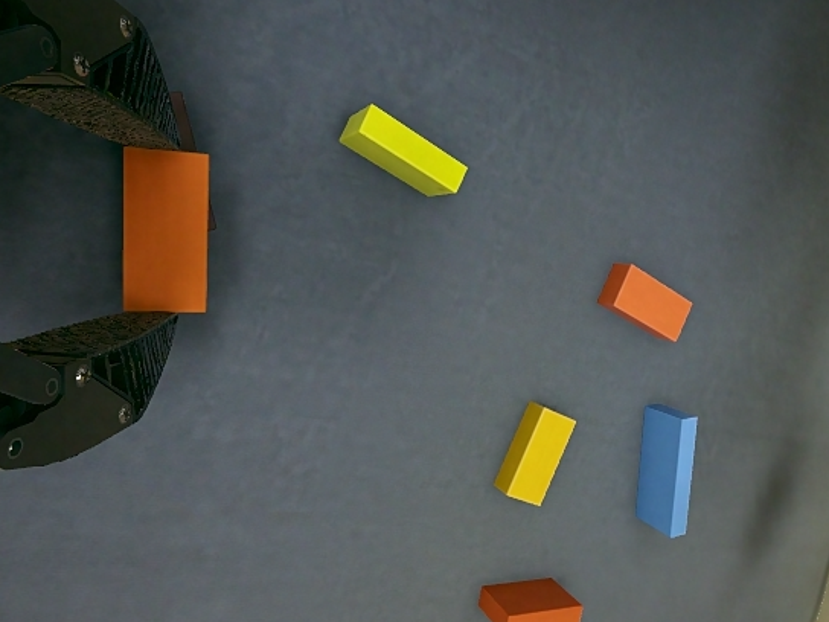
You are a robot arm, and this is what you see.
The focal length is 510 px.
How far apart, point to point, are the orange block located at x=156, y=223 and the red-orange block located at x=538, y=596? Measure in mm. Tell me briefly. Answer: I'd say 317 millimeters.
What's the actual width across the golden yellow block located at x=532, y=447? Measure in mm. Tell me briefly. Answer: It measures about 31 millimeters.
I need to know which is nearer the camera, the orange block located at x=156, y=223 or the blue block located at x=663, y=477. Tell me briefly. Answer: The orange block is the nearer one.
From the camera's point of view, is the yellow block located at x=427, y=168 or the golden yellow block located at x=532, y=447 farther away? Tell me briefly. Answer: That would be the golden yellow block.
How much length does the orange block located at x=156, y=223 have? Measure in mm. Tell me briefly. Answer: It comes to about 57 millimeters.
From the image, estimate how long the golden yellow block located at x=532, y=447 really is. Measure in mm. Tell me briefly. Answer: around 58 millimeters
